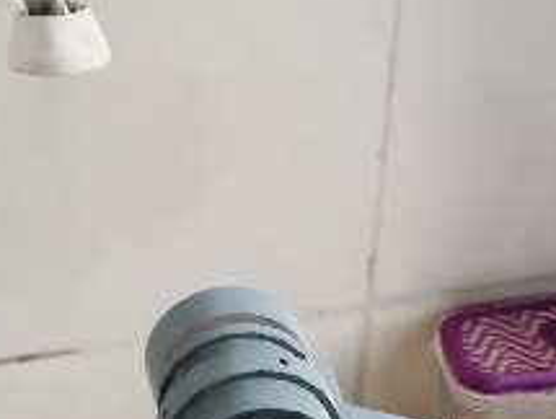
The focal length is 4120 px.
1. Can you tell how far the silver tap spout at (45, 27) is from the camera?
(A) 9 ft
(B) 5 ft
B
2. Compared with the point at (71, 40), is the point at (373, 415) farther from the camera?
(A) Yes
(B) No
B
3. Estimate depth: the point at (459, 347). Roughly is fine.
6 ft
